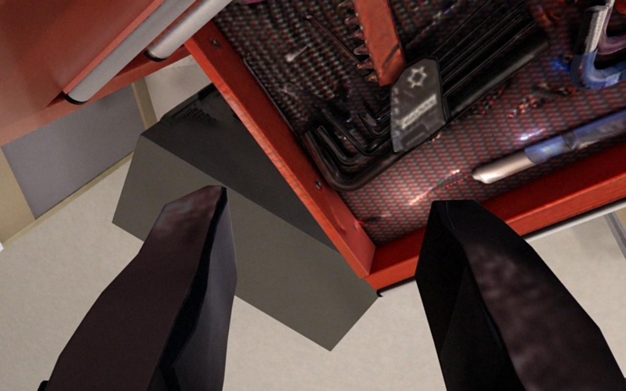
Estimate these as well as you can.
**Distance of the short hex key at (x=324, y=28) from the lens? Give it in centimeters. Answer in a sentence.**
Along the camera's viewing axis, the short hex key at (x=324, y=28) is 25.8cm out.

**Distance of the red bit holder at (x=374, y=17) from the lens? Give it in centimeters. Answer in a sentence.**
Along the camera's viewing axis, the red bit holder at (x=374, y=17) is 23.5cm out.

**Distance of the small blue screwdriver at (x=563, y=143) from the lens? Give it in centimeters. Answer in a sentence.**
Along the camera's viewing axis, the small blue screwdriver at (x=563, y=143) is 25.0cm out.

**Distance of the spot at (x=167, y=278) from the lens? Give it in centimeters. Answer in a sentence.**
Along the camera's viewing axis, the spot at (x=167, y=278) is 7.1cm out.

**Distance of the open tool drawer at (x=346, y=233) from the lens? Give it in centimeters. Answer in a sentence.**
Along the camera's viewing axis, the open tool drawer at (x=346, y=233) is 29.4cm out.

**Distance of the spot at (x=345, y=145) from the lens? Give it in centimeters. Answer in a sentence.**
Along the camera's viewing axis, the spot at (x=345, y=145) is 29.0cm out.

